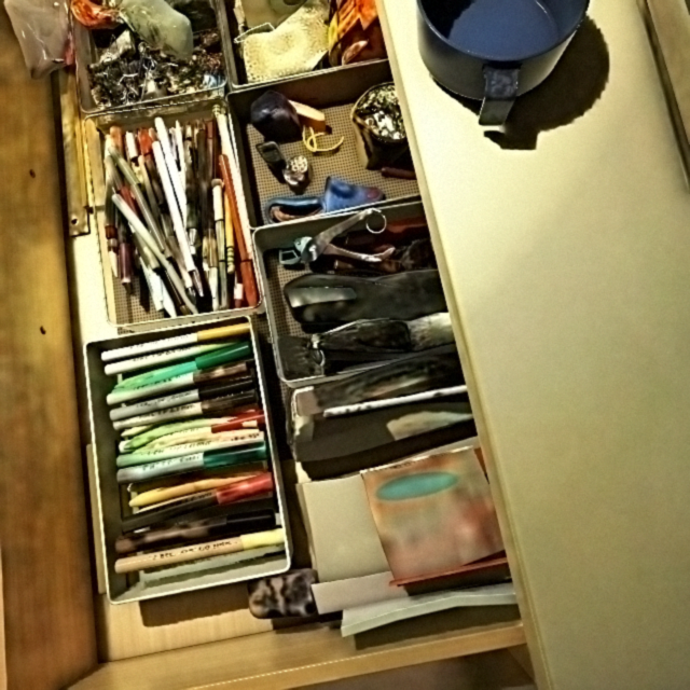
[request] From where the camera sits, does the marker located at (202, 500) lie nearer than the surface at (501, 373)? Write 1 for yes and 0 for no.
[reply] 0
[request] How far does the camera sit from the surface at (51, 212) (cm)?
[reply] 60.6
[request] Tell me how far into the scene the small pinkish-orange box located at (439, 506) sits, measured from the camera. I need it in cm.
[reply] 46.3
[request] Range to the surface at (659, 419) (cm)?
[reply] 35.9
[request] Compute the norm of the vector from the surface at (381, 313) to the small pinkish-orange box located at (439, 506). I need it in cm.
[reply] 18.0
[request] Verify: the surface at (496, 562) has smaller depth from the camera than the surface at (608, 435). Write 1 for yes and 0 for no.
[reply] 0
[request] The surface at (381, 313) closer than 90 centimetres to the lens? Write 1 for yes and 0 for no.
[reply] 1
